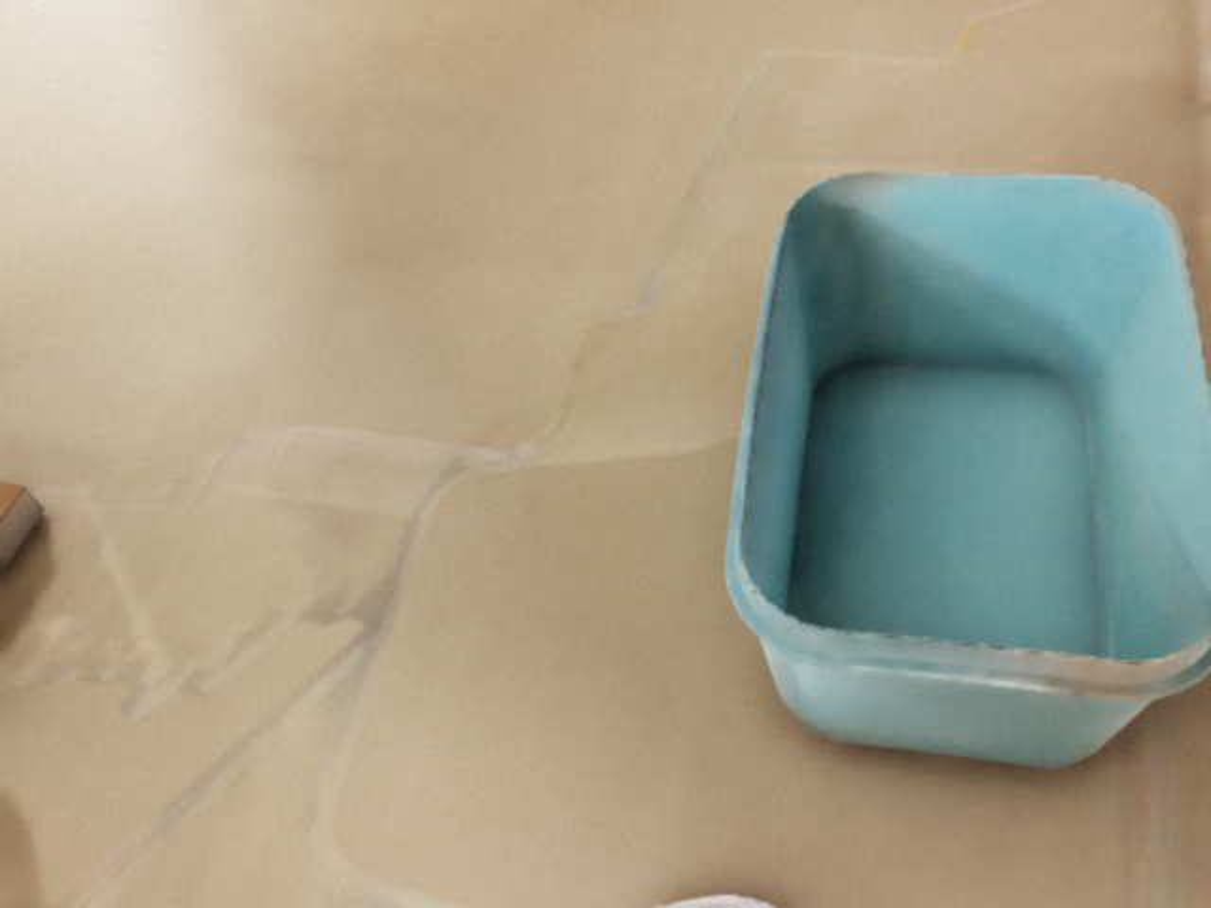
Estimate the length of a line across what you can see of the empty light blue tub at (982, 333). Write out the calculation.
Physical size ~ 14.1 cm
Edge pixels: (964, 756), (979, 174)
Size in the image = sqrt((979 - 964)**2 + (756 - 174)**2) = 582 px
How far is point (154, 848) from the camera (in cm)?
27.4
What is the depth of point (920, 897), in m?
0.24
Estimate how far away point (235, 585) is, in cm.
31.7
